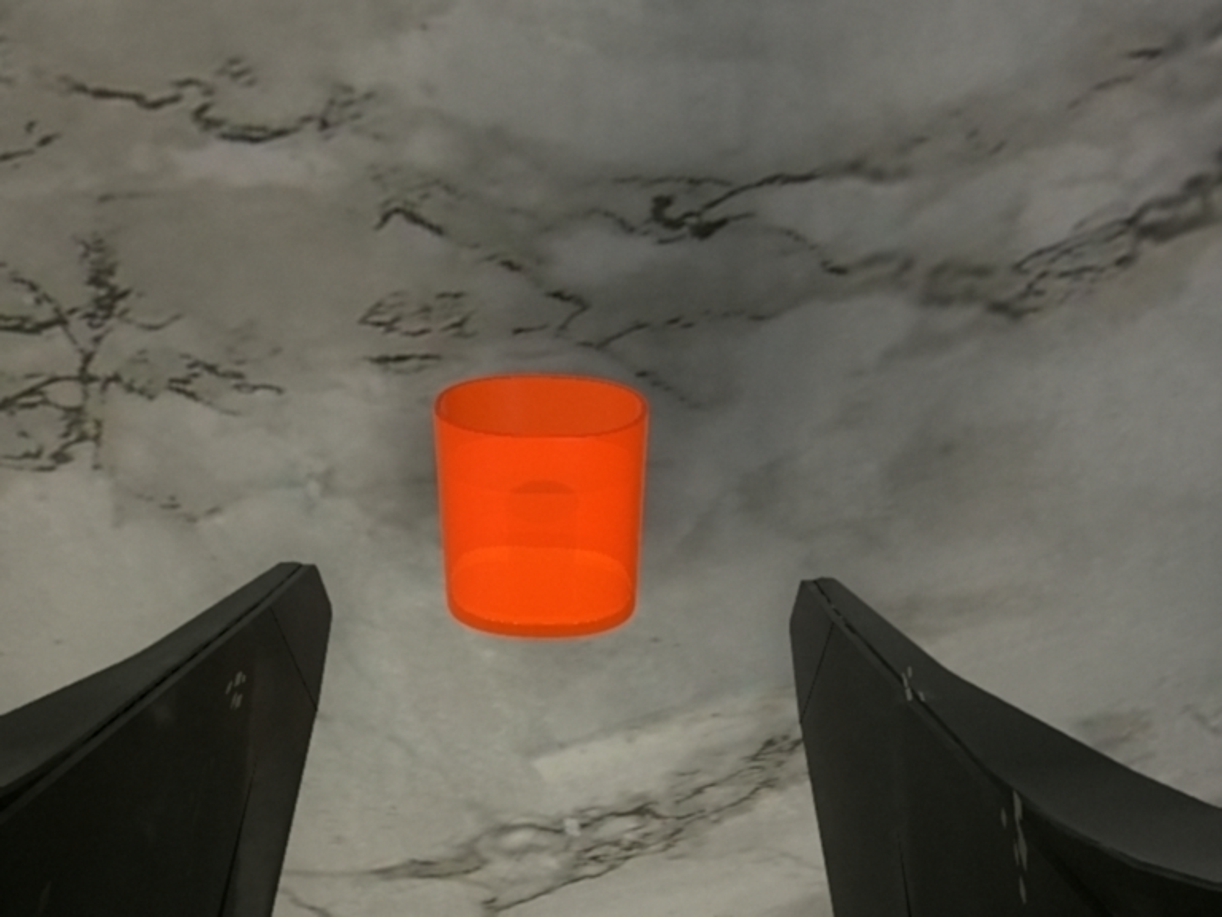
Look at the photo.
0.6 in of clearance, enough for the orange cylinder? Answer yes or no.
no
If I'm looking through this camera, how far away is the orange cylinder?
I'd say 5.4 in.
